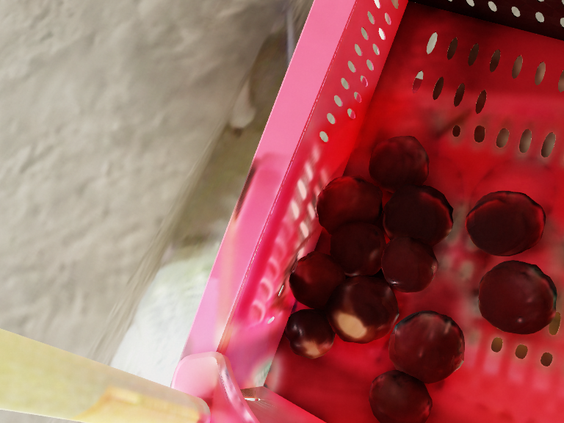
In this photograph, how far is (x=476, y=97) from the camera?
54.6 cm

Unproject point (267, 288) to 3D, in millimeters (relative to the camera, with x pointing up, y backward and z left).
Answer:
(-61, -463, 11)

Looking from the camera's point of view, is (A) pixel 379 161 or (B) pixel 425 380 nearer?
(B) pixel 425 380

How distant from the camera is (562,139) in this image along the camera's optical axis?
0.511 m

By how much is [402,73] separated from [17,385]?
0.469m

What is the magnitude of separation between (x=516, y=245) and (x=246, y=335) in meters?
0.222

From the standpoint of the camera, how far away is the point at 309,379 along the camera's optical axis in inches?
19.08

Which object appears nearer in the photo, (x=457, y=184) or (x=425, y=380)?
(x=425, y=380)

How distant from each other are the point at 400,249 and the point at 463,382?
11.6 centimetres

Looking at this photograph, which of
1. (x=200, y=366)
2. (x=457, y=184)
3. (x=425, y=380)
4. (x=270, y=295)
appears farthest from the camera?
(x=457, y=184)

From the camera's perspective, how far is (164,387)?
0.332m

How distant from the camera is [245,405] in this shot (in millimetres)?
394

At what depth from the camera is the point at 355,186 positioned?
489 millimetres

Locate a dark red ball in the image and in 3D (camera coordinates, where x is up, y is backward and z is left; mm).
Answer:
(367,250), at (-32, -466, -69)

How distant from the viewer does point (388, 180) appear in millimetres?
497

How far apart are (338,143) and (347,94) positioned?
4.5 centimetres

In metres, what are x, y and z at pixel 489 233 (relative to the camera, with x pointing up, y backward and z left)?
(-0.017, -0.454, -0.163)

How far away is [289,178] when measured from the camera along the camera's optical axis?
1.502 ft
